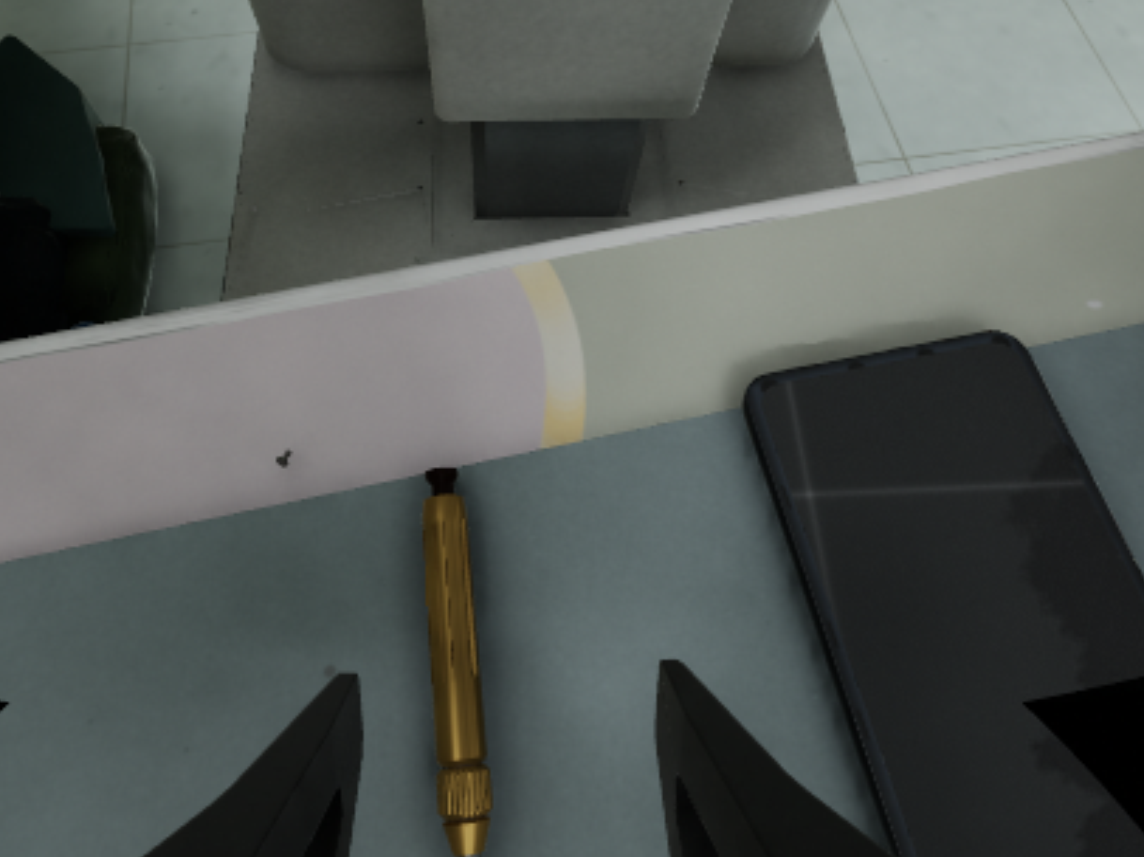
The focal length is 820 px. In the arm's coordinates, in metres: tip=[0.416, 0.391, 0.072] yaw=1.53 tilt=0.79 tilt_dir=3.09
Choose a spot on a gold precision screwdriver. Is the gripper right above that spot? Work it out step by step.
Gold precision screwdriver: pixel (463, 742)
Going straight down, the gripper lands at: (505, 705)
Offset right in the image ≈ -0.009 m
Offset up in the image ≈ -0.007 m
Image right, in the arm's axes = (cos(yaw), sin(yaw)) = (cos(1.53), sin(1.53)) = (0.041, 0.999)
Image up, in the arm's axes = (-sin(yaw), cos(yaw)) = (-0.999, 0.041)
Move = offset right * image right + offset up * image up = -0.009 * (0.041, 0.999) + (-0.007) * (-0.999, 0.041) = (0.007, -0.009) m
New position = tip + move = (0.416, 0.391) + (0.007, -0.009) = (0.423, 0.382) m
Length of the move = sqrt(0.007^2 + (-0.009)^2) = 0.011 m
Lined up (within 0.02 m)? 0.011 < 0.02, so yes
